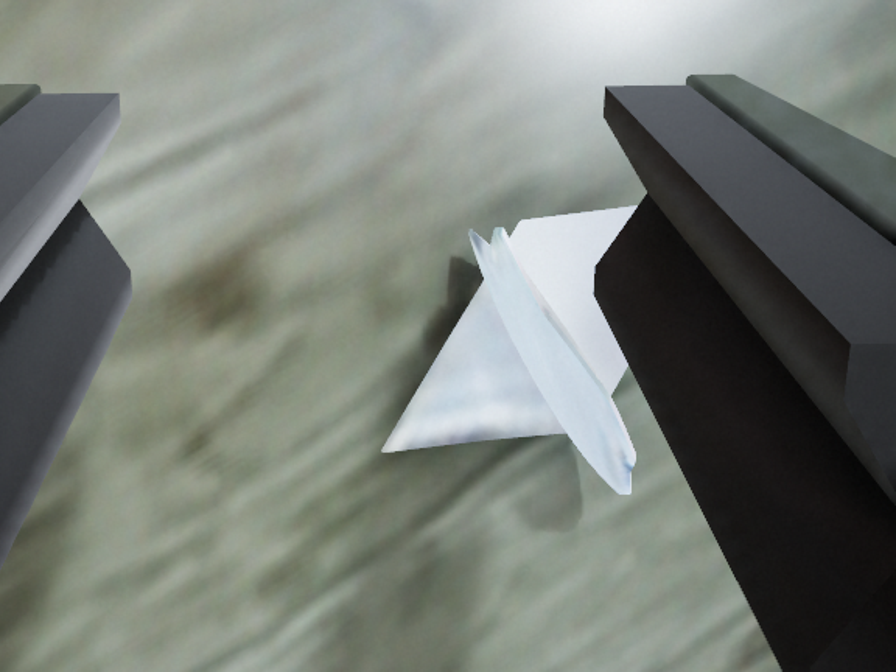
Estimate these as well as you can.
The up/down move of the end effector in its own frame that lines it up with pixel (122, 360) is 1.6 in down.
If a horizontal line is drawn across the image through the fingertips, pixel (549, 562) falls below it.
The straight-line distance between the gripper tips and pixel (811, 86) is 3.9 in.
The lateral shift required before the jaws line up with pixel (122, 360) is 1.4 in left.
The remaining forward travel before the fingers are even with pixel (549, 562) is 2.0 in.
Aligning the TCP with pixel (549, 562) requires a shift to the right.
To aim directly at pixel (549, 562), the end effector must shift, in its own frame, down.
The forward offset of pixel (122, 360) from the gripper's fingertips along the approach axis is 2.4 in.
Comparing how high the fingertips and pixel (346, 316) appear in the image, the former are higher.
